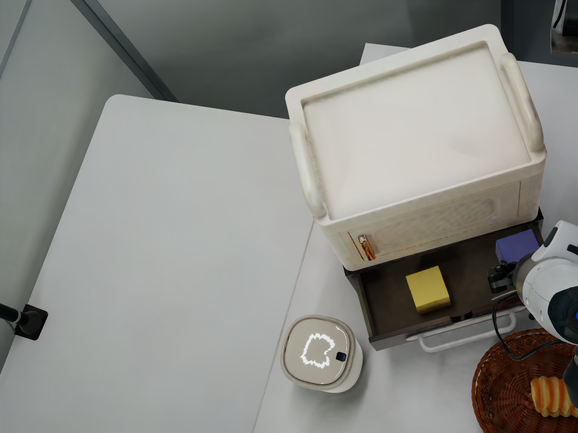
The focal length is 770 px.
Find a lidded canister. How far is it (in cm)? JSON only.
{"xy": [337, 367], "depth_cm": 137.2}
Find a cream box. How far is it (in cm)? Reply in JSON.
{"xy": [396, 144], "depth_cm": 117.1}
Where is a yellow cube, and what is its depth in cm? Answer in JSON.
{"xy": [424, 282], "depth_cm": 133.6}
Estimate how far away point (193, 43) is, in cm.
203.6
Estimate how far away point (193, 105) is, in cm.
180.8
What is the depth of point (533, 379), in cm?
137.7
